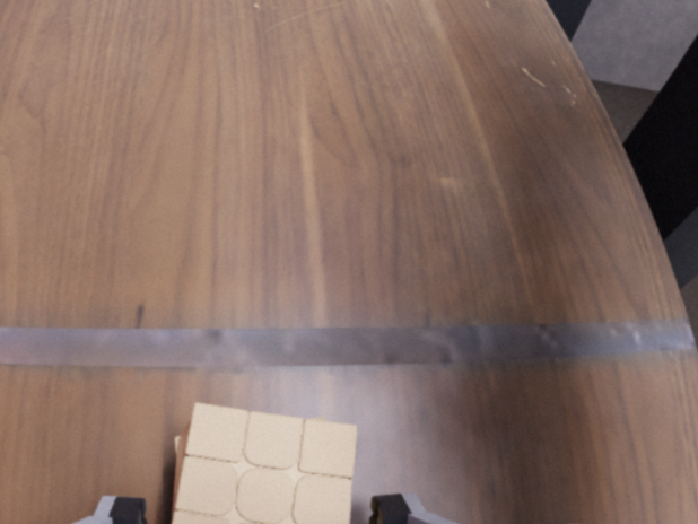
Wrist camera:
Operator: Of the spot at (523, 479) and the spot at (628, 207), which sits deeper in the scene?
Robot: The spot at (628, 207)
Operator: Of the spot at (494, 482) and the spot at (619, 300), which sits deeper in the scene?
Robot: The spot at (619, 300)
Operator: Of the spot at (33, 46) and the spot at (32, 197), which sits deeper in the scene?
Robot: The spot at (33, 46)
Operator: How far away from the viewer does the spot at (133, 188) sit? Say it as you would aloud.
Robot: Twenty-eight centimetres
